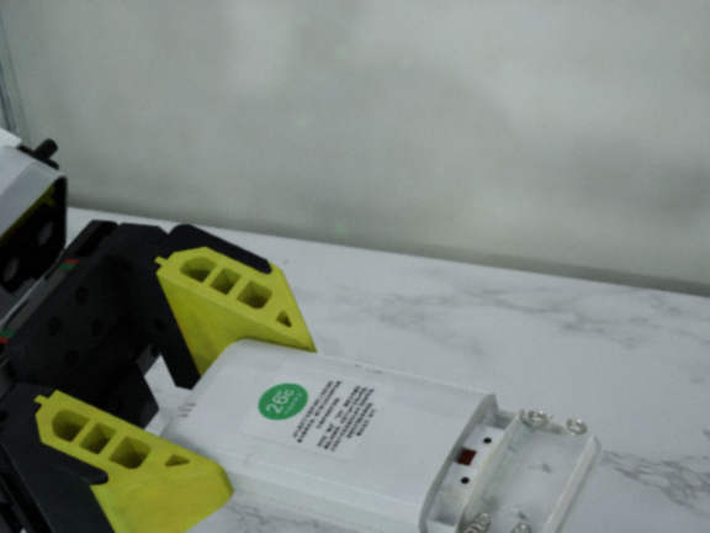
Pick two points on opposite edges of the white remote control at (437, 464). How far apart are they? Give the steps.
Physical size ~ 12.8 cm
Edge pixels: (180, 406), (582, 497)
Size in the image = sqrt((582 - 180)**2 + (497 - 406)**2) = 412 px
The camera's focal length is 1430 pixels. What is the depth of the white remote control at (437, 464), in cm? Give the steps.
Distance from the camera = focal length * physical size / size in the image = 1430 * 12.8 / 412 = 44.4 cm
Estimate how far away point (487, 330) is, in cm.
78.5
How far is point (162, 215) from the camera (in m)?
1.07
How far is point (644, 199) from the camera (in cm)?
81.0
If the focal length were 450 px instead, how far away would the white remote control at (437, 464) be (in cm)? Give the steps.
Distance from the camera = focal length * physical size / size in the image = 450 * 12.8 / 412 = 14.0 cm
